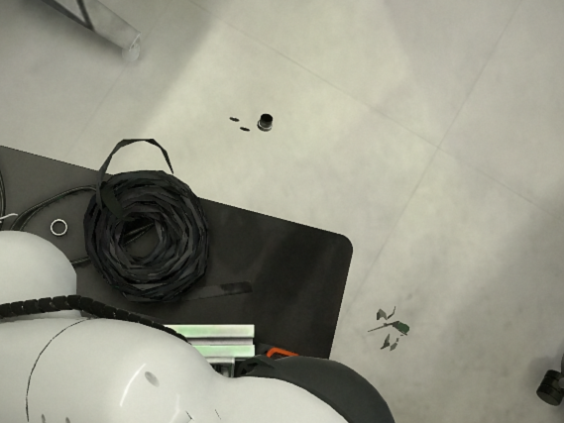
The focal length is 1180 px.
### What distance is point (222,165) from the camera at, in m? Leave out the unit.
2.27

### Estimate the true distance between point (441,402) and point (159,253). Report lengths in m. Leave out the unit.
0.97

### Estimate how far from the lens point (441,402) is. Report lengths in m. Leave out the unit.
2.21

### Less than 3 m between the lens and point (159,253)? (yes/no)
Yes.

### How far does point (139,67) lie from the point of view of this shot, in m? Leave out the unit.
2.29

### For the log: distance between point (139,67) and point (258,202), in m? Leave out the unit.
0.35

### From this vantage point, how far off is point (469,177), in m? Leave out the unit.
2.33

